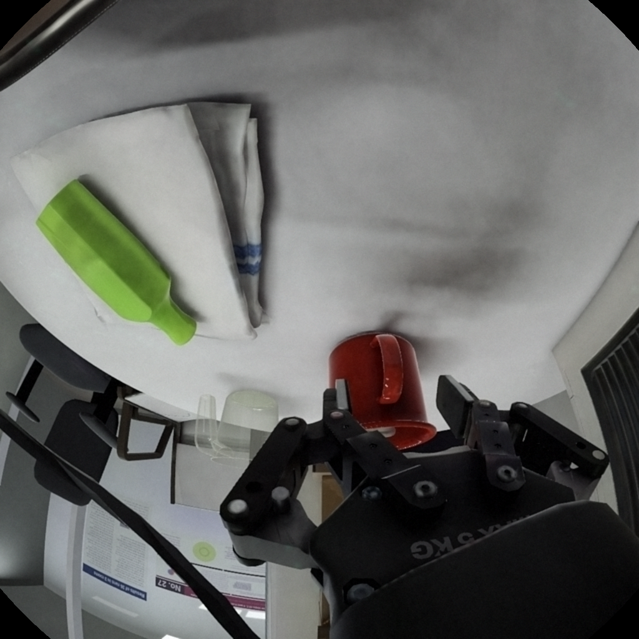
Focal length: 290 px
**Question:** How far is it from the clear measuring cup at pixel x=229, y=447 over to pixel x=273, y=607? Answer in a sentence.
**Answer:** Pixel x=273, y=607 lies at a distance from the clear measuring cup at pixel x=229, y=447 of about 1165 millimeters.

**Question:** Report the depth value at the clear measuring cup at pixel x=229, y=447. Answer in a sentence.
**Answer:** The distance from the camera to the clear measuring cup at pixel x=229, y=447 is 272 millimeters.

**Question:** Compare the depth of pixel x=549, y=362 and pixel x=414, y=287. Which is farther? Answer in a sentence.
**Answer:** Checking pixel x=549, y=362 against pixel x=414, y=287, the farther from the camera turns out to be pixel x=549, y=362.

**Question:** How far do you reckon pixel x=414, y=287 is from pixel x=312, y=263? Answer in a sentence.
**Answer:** Going straight from pixel x=414, y=287 to pixel x=312, y=263 covers 73 millimeters.

